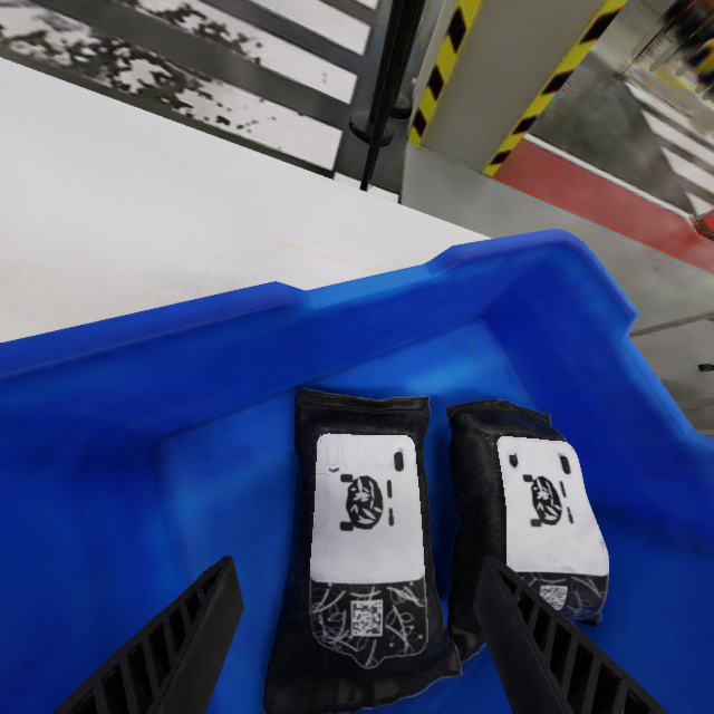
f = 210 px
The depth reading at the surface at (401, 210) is 0.23m.
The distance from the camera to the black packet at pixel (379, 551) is 0.10m.
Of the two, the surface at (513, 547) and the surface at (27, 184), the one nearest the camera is the surface at (513, 547).
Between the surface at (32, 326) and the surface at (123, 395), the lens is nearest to the surface at (123, 395).
